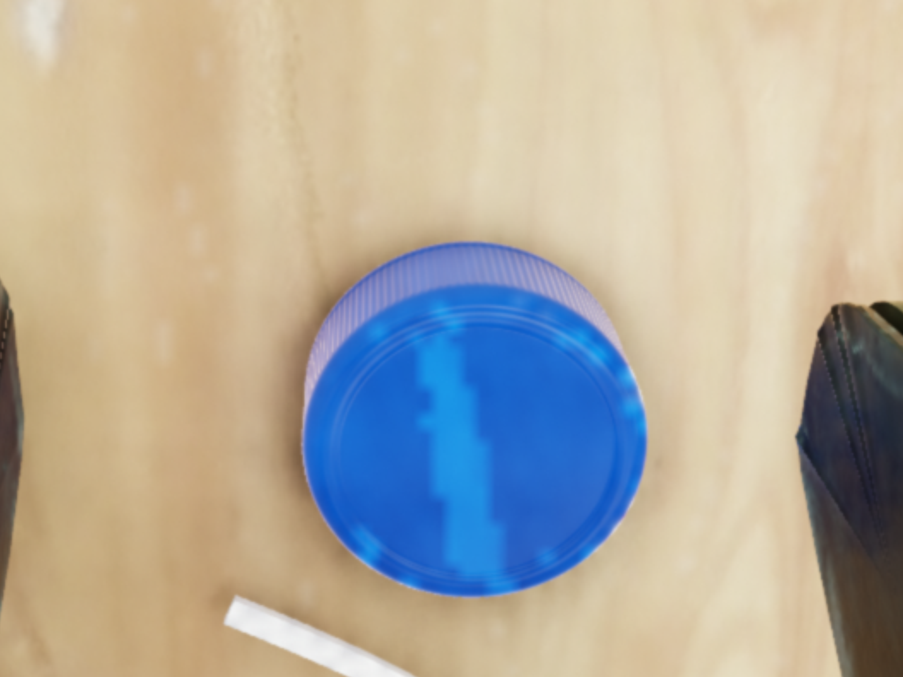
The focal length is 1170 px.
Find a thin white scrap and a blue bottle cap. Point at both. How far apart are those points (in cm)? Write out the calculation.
Thin white scrap: at (300, 638), depth ≈ 11.6 cm
Blue bottle cap: at (409, 406), depth ≈ 9.8 cm
Offset in the image plane ≈ 2.9 cm
Depth offset = 11.6 - 9.8 = 1.8 cm
Straight-line distance = √(offset in the image plane² + depth offset²) = √(2.9² + 1.8²) = 3.4 cm
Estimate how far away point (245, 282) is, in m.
0.108
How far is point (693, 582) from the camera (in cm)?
11.7
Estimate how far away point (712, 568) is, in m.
0.117
